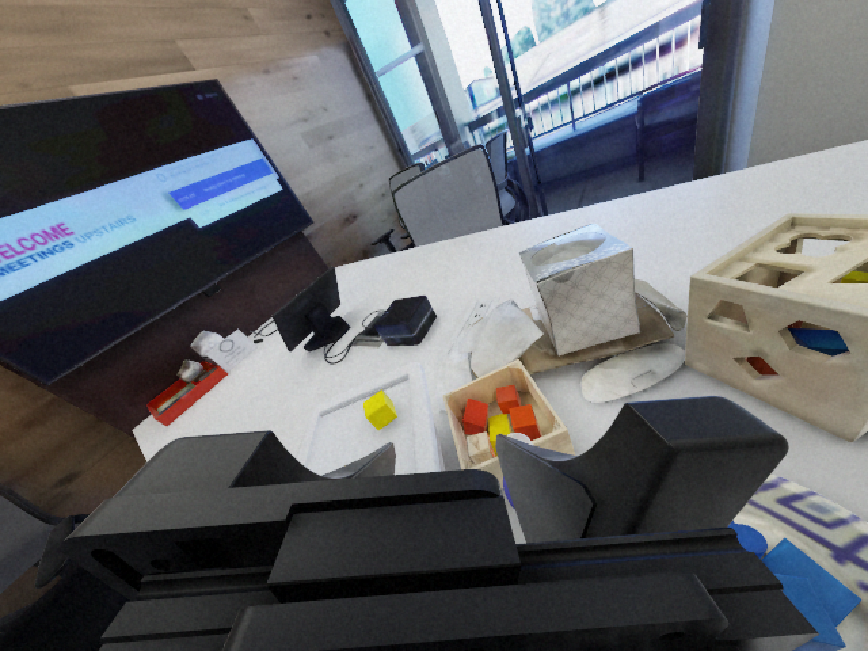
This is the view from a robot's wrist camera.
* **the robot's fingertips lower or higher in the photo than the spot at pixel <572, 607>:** higher
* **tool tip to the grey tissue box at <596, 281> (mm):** 288
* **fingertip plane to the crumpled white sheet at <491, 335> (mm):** 297
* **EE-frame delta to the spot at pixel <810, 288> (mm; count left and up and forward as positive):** -329, 47, 111
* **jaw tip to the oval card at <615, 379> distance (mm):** 344
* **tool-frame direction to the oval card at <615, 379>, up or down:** down
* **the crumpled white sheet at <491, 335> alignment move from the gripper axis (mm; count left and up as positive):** -104, -104
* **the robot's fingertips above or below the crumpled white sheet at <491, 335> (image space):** below
